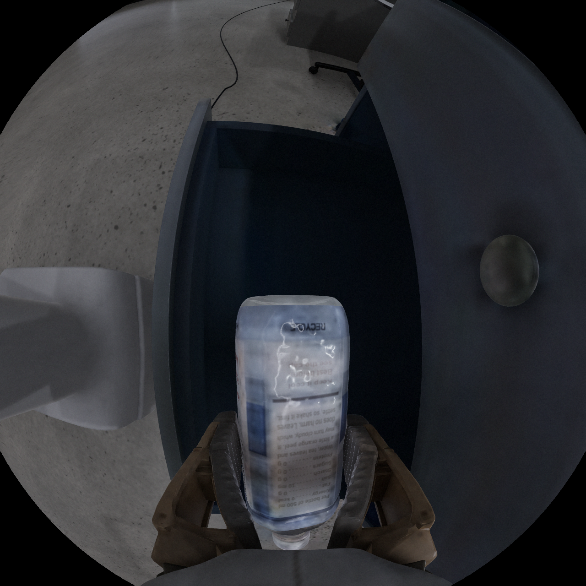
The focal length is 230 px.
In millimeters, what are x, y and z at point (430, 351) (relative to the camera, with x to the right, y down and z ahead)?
(90, 38, 129)

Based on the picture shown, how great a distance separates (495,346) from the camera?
0.081m

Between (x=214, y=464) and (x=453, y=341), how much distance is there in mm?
138

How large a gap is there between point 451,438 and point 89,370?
0.491 metres

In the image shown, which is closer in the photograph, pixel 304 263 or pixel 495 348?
pixel 495 348

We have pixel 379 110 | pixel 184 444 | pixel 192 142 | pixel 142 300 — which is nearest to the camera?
pixel 379 110

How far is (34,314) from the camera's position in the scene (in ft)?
0.552

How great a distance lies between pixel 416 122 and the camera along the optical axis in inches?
4.91

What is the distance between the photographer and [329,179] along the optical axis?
391mm

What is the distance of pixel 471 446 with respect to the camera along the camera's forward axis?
3.17 inches

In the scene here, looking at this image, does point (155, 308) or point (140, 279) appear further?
point (140, 279)

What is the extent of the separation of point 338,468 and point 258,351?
0.085m

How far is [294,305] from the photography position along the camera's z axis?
0.342ft

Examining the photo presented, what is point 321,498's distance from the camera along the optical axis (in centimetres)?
9.4

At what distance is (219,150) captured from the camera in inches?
11.80

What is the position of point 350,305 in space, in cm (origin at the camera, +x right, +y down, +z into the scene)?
(9.4, 2.0, 36.3)

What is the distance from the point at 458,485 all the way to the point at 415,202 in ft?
0.638
